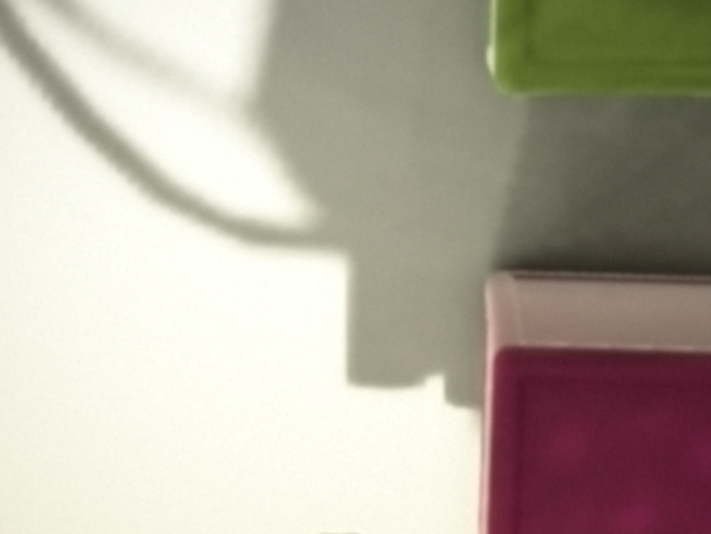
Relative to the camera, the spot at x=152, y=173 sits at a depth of 22.8 cm.
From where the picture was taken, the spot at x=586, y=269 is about 22.5 cm away.
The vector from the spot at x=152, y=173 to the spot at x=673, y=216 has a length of 9.6 cm.
